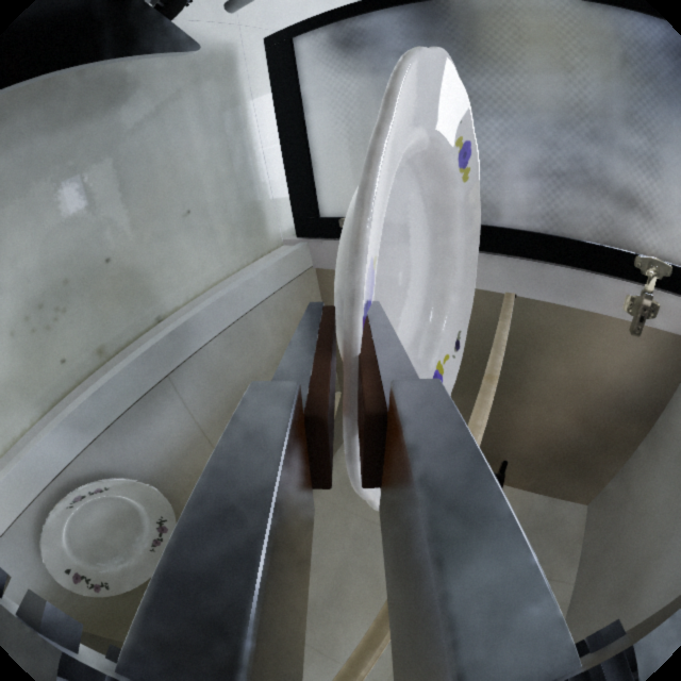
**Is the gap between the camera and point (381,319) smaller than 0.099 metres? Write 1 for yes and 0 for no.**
1

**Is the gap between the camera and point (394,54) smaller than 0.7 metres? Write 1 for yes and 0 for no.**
1

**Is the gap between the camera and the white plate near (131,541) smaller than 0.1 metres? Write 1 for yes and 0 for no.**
0

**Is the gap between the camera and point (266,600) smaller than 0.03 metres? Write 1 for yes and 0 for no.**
1

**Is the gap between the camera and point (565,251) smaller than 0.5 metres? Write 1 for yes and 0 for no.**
1

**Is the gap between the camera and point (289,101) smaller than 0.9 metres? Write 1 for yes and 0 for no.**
1

